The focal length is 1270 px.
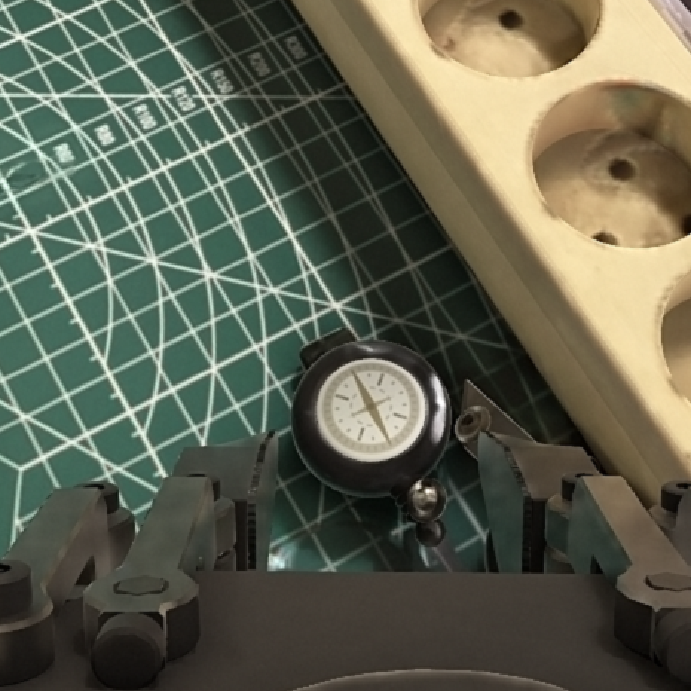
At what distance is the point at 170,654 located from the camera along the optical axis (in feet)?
0.397

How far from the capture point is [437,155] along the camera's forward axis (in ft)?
0.880

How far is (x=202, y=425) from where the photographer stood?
0.271 m

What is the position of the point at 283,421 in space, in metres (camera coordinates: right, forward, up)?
(-0.013, 0.271, -0.016)

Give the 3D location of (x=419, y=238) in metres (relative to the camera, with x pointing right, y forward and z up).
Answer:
(0.017, 0.288, 0.024)

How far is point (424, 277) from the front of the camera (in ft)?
0.934

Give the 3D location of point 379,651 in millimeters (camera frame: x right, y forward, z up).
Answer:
(3, 124, -30)

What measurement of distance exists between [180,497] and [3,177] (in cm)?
16.6

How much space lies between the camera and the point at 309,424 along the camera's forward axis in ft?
0.834

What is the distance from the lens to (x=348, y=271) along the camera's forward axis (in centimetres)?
28.5

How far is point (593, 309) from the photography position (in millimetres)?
235

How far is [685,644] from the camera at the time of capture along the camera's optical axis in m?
0.116

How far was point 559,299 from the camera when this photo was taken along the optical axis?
0.243 m
